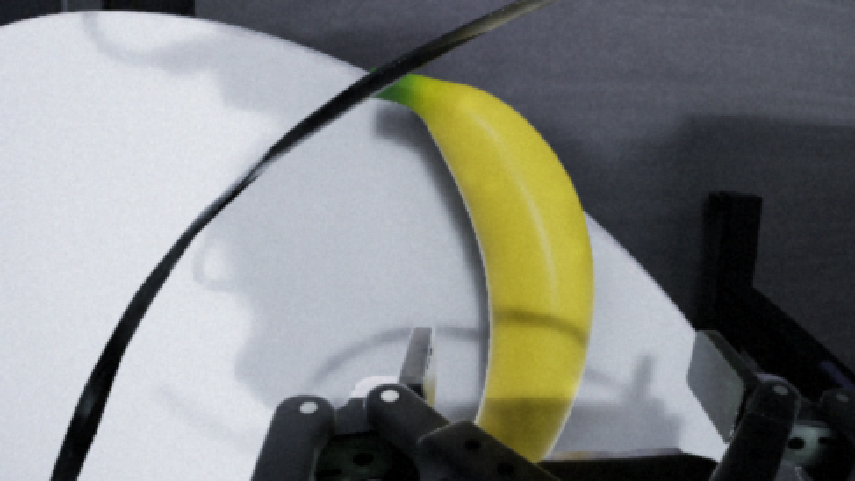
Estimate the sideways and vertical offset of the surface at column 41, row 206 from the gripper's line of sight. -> About 23.3cm left and 5.5cm up.
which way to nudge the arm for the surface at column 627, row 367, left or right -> Should be right.
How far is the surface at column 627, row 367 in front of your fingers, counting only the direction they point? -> The surface at column 627, row 367: 2.4cm.
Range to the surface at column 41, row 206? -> Its depth is about 16.4cm.
